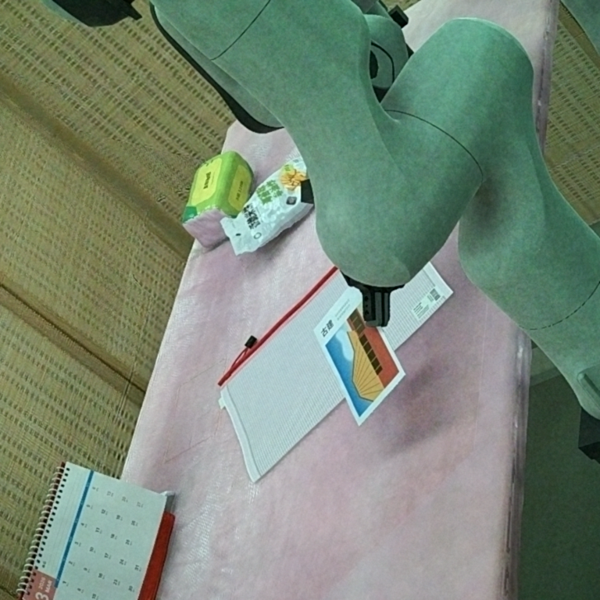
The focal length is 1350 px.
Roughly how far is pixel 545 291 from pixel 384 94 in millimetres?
379

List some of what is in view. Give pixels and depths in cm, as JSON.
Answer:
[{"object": "green tissue pack", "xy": [201, 218], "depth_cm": 215.0}, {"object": "postcard", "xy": [360, 384], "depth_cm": 152.7}]

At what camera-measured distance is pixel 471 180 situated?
1.123 meters

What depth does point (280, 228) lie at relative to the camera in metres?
2.019

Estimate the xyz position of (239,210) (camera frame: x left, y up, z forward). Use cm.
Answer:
(9.7, 14.3, 216.1)

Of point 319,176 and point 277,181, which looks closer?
point 319,176

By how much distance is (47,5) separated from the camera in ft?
3.728

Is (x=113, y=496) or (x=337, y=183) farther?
(x=113, y=496)

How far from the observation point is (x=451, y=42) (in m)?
1.136

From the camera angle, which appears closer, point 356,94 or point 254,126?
point 356,94

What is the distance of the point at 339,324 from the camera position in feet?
5.130

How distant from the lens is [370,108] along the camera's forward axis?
3.533 feet

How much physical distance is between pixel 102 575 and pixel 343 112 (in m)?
0.802

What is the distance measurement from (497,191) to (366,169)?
148mm

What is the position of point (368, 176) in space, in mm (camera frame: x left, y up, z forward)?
(-55, 100, 1085)

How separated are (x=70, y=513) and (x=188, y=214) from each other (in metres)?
0.643

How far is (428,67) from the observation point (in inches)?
44.48

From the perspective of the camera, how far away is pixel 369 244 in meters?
1.089
